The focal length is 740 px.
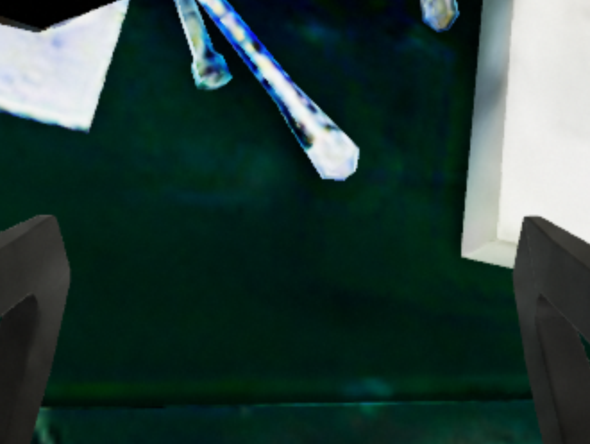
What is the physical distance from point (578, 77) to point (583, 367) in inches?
8.40

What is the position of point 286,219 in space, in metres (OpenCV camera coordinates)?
(-0.003, -0.001, 0.287)

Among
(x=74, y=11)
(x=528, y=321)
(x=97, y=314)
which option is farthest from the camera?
(x=97, y=314)

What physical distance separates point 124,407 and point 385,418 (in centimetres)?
9.1

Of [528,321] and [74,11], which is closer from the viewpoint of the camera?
[74,11]

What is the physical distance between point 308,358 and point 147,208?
0.268 ft

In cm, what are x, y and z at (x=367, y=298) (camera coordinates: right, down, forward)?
(2.8, 3.0, 28.6)

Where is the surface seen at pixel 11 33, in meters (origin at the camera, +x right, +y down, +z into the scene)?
(-0.106, -0.071, 0.279)

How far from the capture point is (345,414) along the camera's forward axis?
262 millimetres

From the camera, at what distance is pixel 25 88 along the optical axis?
10.78 inches

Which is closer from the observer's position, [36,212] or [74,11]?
[74,11]

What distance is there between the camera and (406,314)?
288mm

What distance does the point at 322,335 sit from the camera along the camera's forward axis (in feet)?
0.912

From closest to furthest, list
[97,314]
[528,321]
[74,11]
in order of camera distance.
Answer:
1. [74,11]
2. [528,321]
3. [97,314]

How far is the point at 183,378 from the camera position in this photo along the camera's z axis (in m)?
0.262

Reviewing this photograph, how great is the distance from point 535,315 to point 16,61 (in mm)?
225

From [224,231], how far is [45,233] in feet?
0.514

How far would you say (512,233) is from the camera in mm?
270

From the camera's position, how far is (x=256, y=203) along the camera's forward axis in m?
0.286

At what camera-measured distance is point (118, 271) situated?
267mm

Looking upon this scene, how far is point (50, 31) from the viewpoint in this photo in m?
0.283

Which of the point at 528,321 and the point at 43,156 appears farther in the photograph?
the point at 43,156

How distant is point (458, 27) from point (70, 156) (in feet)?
0.586
